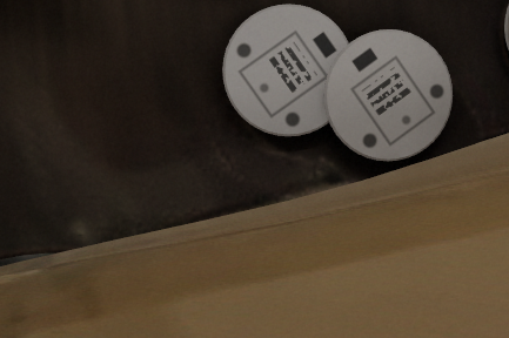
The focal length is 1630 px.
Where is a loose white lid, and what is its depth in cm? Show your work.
Pixel: (376, 114)
Opposite edges: (387, 29), (387, 160)
Size in pixels = 160 − 29 = 131 px
Physical size ≈ 3.9 cm
Depth = focal length × physical size / size in pixels = 1630 × 3.9 / 131 = 48.5 cm
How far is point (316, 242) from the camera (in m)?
0.291
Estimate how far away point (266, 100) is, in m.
0.479
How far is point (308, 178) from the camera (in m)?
0.490
